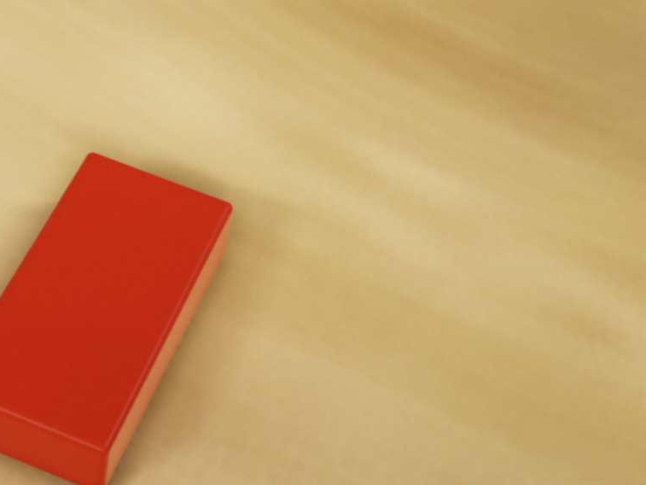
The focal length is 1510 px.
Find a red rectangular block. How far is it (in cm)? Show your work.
Position in the image: (97, 340)
Opposite edges: (11, 278), (170, 358)
Size in the image = sqrt((170 - 11)^2 + (358 - 278)^2) = 178 px
Actual size: about 3.2 cm
Distance from the camera = focal length * actual size / size in the image = 1510 * 3.2 / 178 = 27.1 cm
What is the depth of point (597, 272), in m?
0.303
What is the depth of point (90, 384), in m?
0.255
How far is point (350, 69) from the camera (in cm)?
33.0
